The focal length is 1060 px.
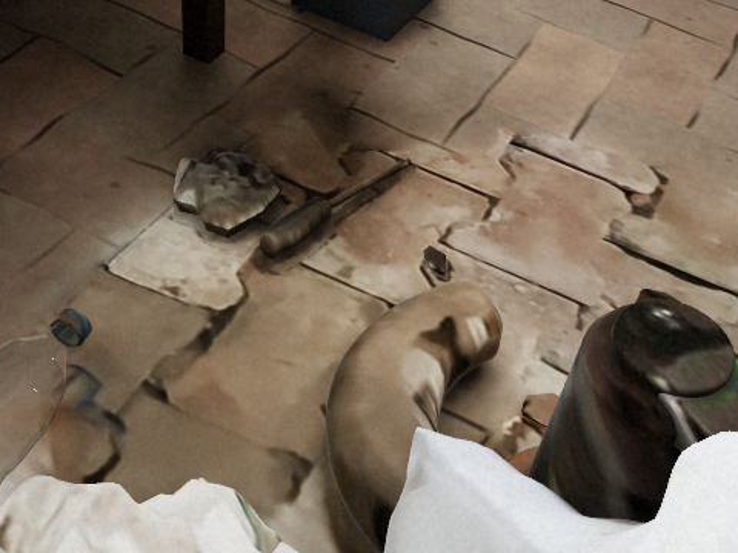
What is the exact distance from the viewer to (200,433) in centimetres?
88.1

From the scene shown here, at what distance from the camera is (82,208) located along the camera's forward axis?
41.35 inches

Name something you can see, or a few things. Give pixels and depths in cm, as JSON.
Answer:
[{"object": "bent pipe", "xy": [385, 412], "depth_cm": 82.9}, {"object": "screwdriver", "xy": [277, 234], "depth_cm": 101.8}]

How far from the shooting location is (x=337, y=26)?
1336 millimetres

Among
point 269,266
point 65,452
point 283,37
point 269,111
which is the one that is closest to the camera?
point 65,452

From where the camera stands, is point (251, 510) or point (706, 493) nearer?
point (706, 493)

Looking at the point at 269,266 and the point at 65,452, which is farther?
the point at 269,266

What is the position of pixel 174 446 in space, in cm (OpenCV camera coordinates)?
(-15.8, 13.8, 87.0)

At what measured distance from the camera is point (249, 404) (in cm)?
90.8

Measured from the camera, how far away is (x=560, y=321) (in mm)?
1023

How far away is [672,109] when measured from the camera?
1.304m

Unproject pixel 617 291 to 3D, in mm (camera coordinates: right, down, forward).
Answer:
(250, 15, 1064)

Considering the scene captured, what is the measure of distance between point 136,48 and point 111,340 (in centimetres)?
44.8

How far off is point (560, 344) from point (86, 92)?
586 millimetres

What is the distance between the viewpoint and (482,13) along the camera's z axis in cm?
140.5

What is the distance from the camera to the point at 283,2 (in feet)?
4.460

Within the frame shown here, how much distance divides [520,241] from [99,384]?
1.471ft

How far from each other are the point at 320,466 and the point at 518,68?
0.654 m
